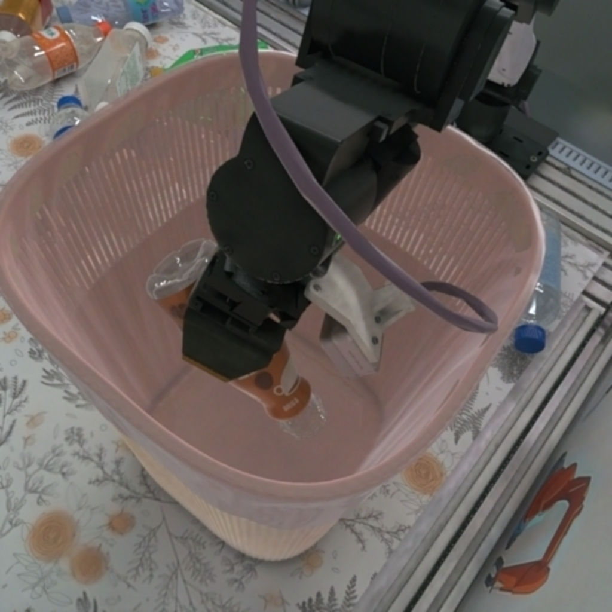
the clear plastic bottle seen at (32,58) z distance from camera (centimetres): 73.4
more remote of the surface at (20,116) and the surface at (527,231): surface at (20,116)
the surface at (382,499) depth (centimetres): 52.0
